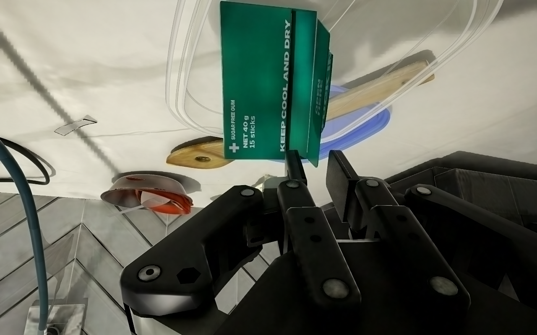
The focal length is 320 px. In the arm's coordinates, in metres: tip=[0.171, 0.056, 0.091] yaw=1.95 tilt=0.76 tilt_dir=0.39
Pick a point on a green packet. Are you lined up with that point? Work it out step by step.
Green packet: pixel (271, 116)
Going straight down, the gripper lands at: (303, 57)
Offset right in the picture ≈ -0.019 m
Offset up in the picture ≈ -0.016 m
Picture right, in the arm's axes = (cos(yaw), sin(yaw)) = (cos(1.95), sin(1.95)) = (-0.370, 0.929)
Picture up, in the arm's axes = (-sin(yaw), cos(yaw)) = (-0.929, -0.370)
Move = offset right · picture right + offset up · picture up = -0.019 · (-0.370, 0.929) + (-0.016) · (-0.929, -0.370) = (0.022, -0.012) m
Target = tip + move = (0.171, 0.056) + (0.022, -0.012) = (0.193, 0.044) m
Length of the move = √(0.022² + (-0.012)²) = 0.025 m
Lined up (within 0.02 m)? 0.025 ≥ 0.02, so no
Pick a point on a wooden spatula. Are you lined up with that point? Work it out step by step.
Wooden spatula: pixel (218, 159)
Going straight down, the gripper lands at: (303, 57)
Offset right in the picture ≈ -0.072 m
Offset up in the picture ≈ -0.197 m
Picture right, in the arm's axes = (cos(yaw), sin(yaw)) = (cos(1.95), sin(1.95)) = (-0.370, 0.929)
Picture up, in the arm's axes = (-sin(yaw), cos(yaw)) = (-0.929, -0.370)
Move = offset right · picture right + offset up · picture up = -0.072 · (-0.370, 0.929) + (-0.197) · (-0.929, -0.370) = (0.210, 0.006) m
Target = tip + move = (0.171, 0.056) + (0.210, 0.006) = (0.381, 0.062) m
Length of the move = √(0.210² + 0.006²) = 0.210 m
Lined up (within 0.02 m)? 0.210 ≥ 0.02, so no
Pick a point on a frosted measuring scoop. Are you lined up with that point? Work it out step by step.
Frosted measuring scoop: pixel (154, 201)
Going straight down, the gripper lands at: (303, 57)
Offset right in the picture ≈ -0.193 m
Offset up in the picture ≈ -0.361 m
Picture right, in the arm's axes = (cos(yaw), sin(yaw)) = (cos(1.95), sin(1.95)) = (-0.370, 0.929)
Picture up, in the arm's axes = (-sin(yaw), cos(yaw)) = (-0.929, -0.370)
Move = offset right · picture right + offset up · picture up = -0.193 · (-0.370, 0.929) + (-0.361) · (-0.929, -0.370) = (0.407, -0.046) m
Target = tip + move = (0.171, 0.056) + (0.407, -0.046) = (0.578, 0.010) m
Length of the move = √(0.407² + (-0.046)²) = 0.410 m
Lined up (within 0.02 m)? 0.410 ≥ 0.02, so no
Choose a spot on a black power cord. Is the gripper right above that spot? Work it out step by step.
Black power cord: pixel (13, 145)
Going straight down, the gripper lands at: (303, 57)
Offset right in the picture ≈ -0.300 m
Offset up in the picture ≈ -0.183 m
Picture right, in the arm's axes = (cos(yaw), sin(yaw)) = (cos(1.95), sin(1.95)) = (-0.370, 0.929)
Picture up, in the arm's axes = (-sin(yaw), cos(yaw)) = (-0.929, -0.370)
Move = offset right · picture right + offset up · picture up = -0.300 · (-0.370, 0.929) + (-0.183) · (-0.929, -0.370) = (0.281, -0.211) m
Target = tip + move = (0.171, 0.056) + (0.281, -0.211) = (0.452, -0.155) m
Length of the move = √(0.281² + (-0.211)²) = 0.351 m
Lined up (within 0.02 m)? 0.351 ≥ 0.02, so no
